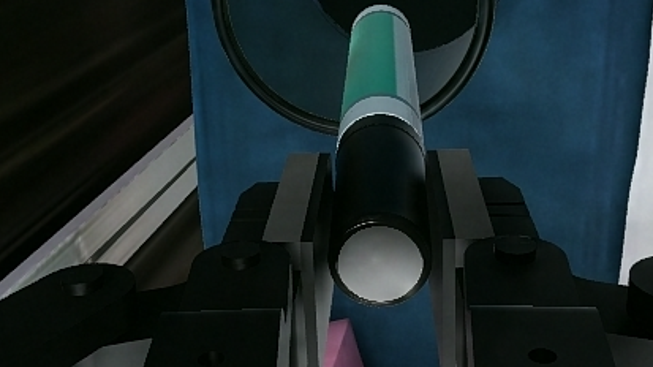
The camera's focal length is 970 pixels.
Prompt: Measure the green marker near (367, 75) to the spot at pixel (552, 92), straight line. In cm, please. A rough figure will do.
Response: 21 centimeters

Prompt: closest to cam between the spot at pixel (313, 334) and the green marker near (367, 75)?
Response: the spot at pixel (313, 334)

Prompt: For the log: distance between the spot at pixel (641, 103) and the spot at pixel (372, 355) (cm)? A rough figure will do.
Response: 17 centimeters

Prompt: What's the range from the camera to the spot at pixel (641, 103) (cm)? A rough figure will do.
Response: 39 centimeters

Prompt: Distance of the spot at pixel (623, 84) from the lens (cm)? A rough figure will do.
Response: 39 centimeters

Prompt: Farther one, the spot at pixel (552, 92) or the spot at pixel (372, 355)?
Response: the spot at pixel (372, 355)

